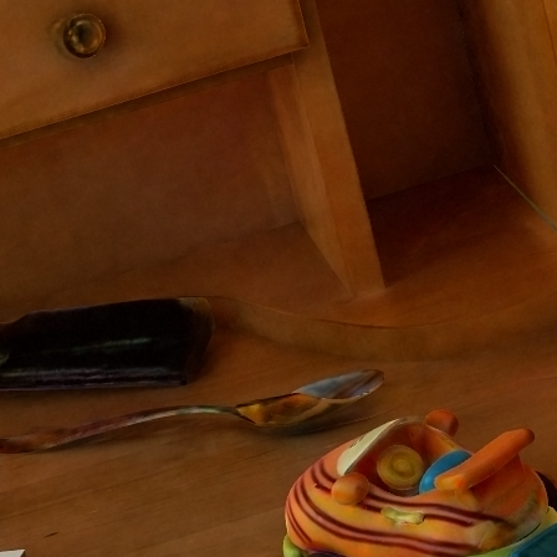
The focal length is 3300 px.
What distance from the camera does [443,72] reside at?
69.50 inches

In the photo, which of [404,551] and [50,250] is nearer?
[404,551]

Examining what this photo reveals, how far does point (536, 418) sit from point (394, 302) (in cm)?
14.9

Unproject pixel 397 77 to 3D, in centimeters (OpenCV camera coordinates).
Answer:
(6.3, -10.7, 176.1)

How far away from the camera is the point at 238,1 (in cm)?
156.9

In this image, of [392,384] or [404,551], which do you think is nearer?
[404,551]

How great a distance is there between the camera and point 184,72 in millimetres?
1574

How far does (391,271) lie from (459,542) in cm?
37.7

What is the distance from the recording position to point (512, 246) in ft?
5.439

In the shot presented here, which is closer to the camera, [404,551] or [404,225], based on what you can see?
[404,551]

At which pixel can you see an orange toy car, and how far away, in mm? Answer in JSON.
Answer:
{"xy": [454, 538], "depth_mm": 1306}

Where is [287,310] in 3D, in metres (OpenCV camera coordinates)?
(0.005, 0.016, 1.652)

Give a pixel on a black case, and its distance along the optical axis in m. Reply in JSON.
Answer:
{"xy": [62, 337], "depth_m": 1.665}

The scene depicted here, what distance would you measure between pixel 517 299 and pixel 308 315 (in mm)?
112

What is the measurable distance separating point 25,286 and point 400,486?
45.5 centimetres

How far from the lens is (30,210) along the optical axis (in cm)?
174.3

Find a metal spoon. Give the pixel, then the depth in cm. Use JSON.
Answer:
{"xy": [294, 405], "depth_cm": 153.0}

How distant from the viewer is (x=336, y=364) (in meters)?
1.619

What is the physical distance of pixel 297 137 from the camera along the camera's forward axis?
1675 mm

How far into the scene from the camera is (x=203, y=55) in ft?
5.161
